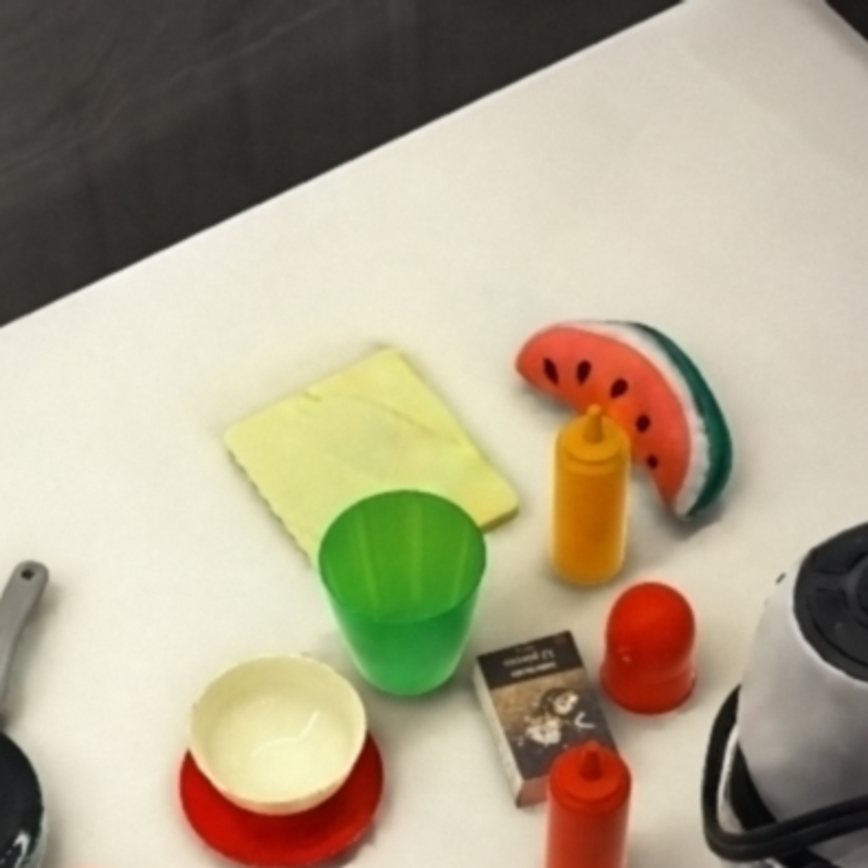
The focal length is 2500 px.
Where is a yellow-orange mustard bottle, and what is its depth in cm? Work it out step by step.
Pixel: (603, 473)
Edges: (554, 493), (628, 496)
Apparent size = sqrt((628 - 554)**2 + (496 - 493)**2) = 74 px
Real size ~ 3.4 cm
Distance from the camera = focal length * real size / apparent size = 2500 * 3.4 / 74 = 114.9 cm
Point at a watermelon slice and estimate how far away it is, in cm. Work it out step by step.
Pixel: (622, 370)
Edges: (558, 323), (728, 478)
Apparent size = sqrt((728 - 558)**2 + (478 - 323)**2) = 230 px
Real size ~ 11.8 cm
Distance from the camera = focal length * real size / apparent size = 2500 * 11.8 / 230 = 128.3 cm
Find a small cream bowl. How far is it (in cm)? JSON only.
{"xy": [304, 706], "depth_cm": 117.3}
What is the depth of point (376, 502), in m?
1.163
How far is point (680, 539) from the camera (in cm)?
122.7
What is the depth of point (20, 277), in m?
1.651
